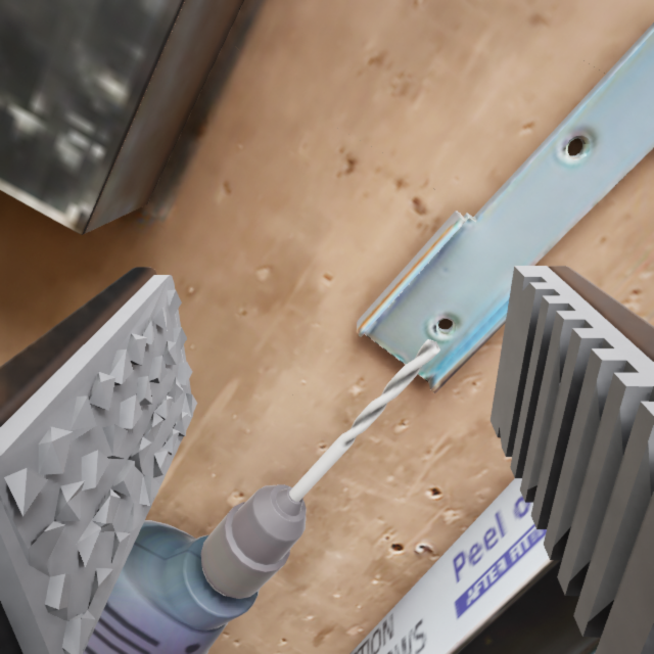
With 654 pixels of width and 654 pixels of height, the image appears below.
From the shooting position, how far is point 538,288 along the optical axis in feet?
0.183

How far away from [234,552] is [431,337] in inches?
4.26

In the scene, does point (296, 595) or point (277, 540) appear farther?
point (296, 595)

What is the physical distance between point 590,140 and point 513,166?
0.89 inches

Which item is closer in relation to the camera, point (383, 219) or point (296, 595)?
point (383, 219)

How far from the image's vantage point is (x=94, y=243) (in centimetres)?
18.4

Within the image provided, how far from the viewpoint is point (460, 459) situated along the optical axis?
0.212m

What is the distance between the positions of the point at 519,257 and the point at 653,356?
135 mm

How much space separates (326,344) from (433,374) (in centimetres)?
4.3

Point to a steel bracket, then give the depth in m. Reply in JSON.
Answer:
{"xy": [510, 222], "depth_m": 0.165}

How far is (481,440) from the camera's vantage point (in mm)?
207

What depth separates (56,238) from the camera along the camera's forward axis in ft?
0.604

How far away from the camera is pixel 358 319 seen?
0.188 meters

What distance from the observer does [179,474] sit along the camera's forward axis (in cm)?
22.7

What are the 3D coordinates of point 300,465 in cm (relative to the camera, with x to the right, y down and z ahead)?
(-1.2, 6.1, 22.0)

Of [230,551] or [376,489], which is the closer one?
[230,551]

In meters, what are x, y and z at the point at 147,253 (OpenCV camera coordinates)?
(-0.066, -0.027, 0.184)

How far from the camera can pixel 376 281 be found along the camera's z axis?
0.596 ft
